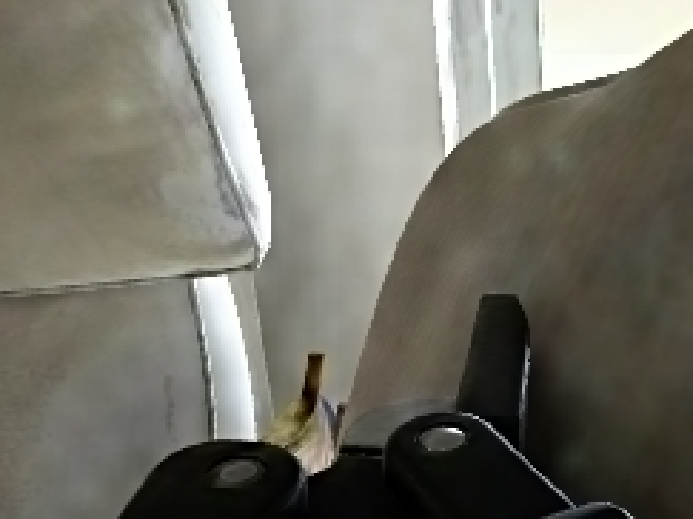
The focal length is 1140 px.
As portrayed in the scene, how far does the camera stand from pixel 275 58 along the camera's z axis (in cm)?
89.8

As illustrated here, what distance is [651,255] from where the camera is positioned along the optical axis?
0.13 metres

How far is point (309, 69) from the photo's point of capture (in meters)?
0.89

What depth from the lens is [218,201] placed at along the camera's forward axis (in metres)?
0.67

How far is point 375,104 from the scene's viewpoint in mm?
892

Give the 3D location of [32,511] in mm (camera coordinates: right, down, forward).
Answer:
(-185, 153, 791)

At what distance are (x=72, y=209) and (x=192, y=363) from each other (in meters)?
0.17

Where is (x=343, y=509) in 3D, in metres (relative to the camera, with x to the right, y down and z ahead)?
(0.000, 0.024, 0.115)

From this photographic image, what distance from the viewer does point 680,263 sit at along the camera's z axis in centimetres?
12.4

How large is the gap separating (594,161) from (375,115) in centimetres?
74.8

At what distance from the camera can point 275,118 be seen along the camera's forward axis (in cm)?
92.0

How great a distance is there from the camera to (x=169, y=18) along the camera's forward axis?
62.1 centimetres

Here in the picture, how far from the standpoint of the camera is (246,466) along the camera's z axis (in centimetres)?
11.4

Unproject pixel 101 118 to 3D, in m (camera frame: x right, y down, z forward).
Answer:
(-0.121, -0.074, 0.627)

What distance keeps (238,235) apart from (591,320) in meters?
0.55
